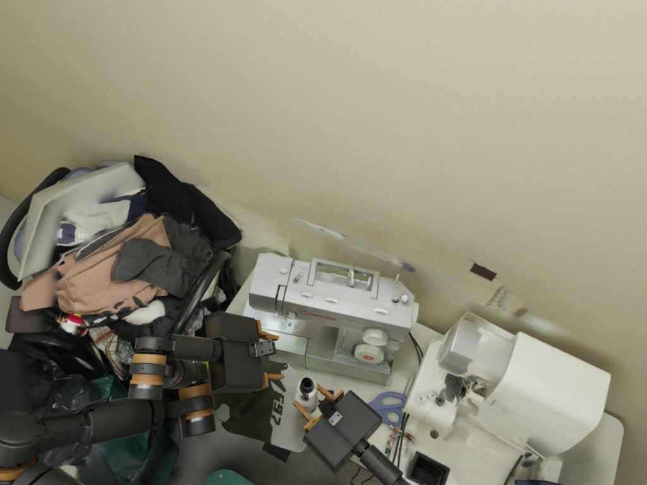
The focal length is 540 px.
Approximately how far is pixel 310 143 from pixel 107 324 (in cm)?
77.4

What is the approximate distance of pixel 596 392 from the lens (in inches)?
45.18

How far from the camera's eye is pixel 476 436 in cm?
135.8

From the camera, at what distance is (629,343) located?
116.6cm

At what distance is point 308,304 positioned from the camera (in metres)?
1.195

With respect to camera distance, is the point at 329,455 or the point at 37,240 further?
the point at 37,240

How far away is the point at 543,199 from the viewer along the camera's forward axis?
956 mm

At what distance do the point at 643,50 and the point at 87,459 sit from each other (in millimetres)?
1525

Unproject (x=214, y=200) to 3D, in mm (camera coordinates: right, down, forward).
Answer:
(-313, -121, 1546)

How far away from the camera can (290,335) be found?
1365 mm

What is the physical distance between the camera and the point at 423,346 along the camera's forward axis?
147.1 cm

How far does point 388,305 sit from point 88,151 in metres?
1.087

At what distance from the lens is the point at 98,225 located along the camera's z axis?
146.2cm

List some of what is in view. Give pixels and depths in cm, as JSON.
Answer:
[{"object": "dark grey garment", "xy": [151, 269], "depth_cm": 145.8}, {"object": "blue handled scissors", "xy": [382, 407], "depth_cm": 137.0}, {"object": "white overlock machine", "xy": [560, 400], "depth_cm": 113.9}, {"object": "pinkish-brown garment", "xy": [59, 285], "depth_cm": 139.8}, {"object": "grey sewing machine", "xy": [352, 335], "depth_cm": 127.6}, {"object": "white cylinder", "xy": [311, 403], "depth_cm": 113.8}]

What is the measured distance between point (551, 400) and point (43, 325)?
4.168 feet

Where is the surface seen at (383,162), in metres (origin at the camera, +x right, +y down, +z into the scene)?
(0.121, -0.160, 1.078)

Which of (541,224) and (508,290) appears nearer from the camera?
(541,224)

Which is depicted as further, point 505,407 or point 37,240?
point 37,240
